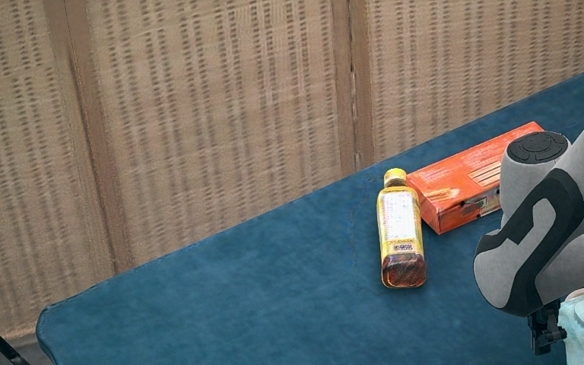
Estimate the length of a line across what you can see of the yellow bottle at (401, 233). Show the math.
Actual size ~ 5.9 cm
Opposite edges: (379, 235), (421, 232)
Size in the image = sqrt((421 - 379)**2 + (235 - 232)**2) = 42 px
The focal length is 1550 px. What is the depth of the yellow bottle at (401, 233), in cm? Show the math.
Depth = focal length * actual size / size in the image = 1550 * 5.9 / 42 = 217.7 cm
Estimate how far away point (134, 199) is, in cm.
298.0
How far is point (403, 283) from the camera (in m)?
2.153
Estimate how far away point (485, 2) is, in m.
2.862
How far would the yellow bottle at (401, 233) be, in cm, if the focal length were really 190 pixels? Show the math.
Depth = focal length * actual size / size in the image = 190 * 5.9 / 42 = 26.7 cm
